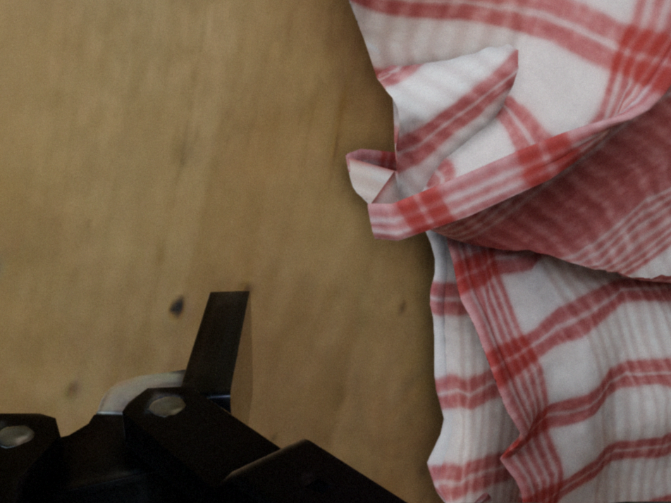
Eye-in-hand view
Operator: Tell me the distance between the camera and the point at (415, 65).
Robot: ~19.6 centimeters.
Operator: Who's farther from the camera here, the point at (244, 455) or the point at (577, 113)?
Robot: The point at (577, 113).
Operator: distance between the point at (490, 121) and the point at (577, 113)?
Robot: ~2.7 centimeters.
